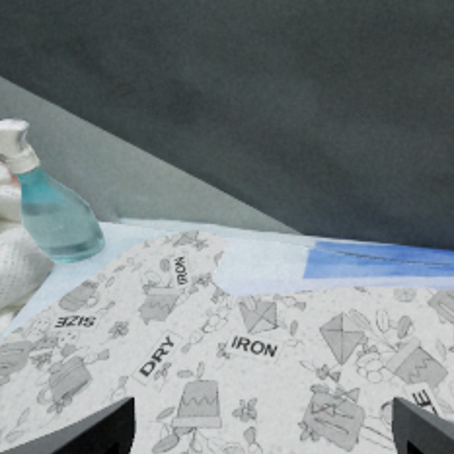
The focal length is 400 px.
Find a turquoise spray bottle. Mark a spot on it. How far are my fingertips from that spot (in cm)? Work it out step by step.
Where the fingertips would meet: pixel (263, 413), depth ≈ 13.8 cm
Turquoise spray bottle: pixel (73, 238), depth ≈ 54.3 cm
Forward = object depth - fingertip depth = 54.3 - 13.8 = 40.5 cm
Right of the fingertips ≈ -26.4 cm
Down from the fingertips ≈ -0.4 cm
Distance = √(forward² + right² + down²) = √(40.5² + (-26.4)² + (-0.4)²) = 48.3 cm
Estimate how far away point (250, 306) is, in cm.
47.1
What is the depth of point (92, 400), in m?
0.41
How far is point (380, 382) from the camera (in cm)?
38.4
